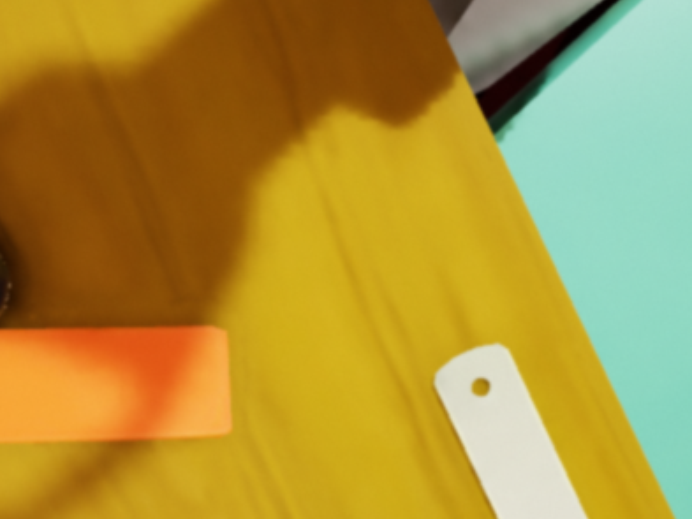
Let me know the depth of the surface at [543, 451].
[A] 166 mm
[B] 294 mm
[B]
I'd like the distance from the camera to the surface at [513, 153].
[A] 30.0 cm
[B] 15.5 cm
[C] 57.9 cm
[C]
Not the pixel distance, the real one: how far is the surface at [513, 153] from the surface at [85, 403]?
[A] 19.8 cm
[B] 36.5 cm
[B]
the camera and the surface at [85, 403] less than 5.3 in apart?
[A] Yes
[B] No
[B]
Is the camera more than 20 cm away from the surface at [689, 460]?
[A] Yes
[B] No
[A]
